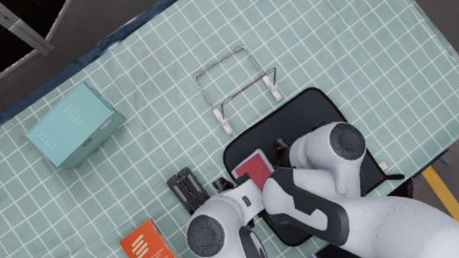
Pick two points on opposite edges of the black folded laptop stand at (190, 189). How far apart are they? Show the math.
Actual size ≈ 6.1 cm
Edge pixels: (177, 199), (199, 183)
Apparent size = √((199 − 177)² + (199 − 183)²) = 27 px
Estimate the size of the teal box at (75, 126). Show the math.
Actual size ≈ 16.5 cm
Edge pixels: (46, 155), (105, 98)
Apparent size = √((105 − 46)² + (155 − 98)²) = 82 px
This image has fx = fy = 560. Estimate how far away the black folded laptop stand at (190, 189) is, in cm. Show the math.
Distance = focal length × actual size / apparent size = 560 × 6.1 / 27 = 126.5 cm
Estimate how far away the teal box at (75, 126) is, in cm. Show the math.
Distance = focal length × actual size / apparent size = 560 × 16.5 / 82 = 112.7 cm
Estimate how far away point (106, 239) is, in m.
1.28
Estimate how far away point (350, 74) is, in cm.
134.9
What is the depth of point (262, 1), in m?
1.36
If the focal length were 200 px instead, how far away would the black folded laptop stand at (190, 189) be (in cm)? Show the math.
Distance = focal length × actual size / apparent size = 200 × 6.1 / 27 = 45.2 cm
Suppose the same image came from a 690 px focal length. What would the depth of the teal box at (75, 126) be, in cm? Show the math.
Distance = focal length × actual size / apparent size = 690 × 16.5 / 82 = 138.8 cm
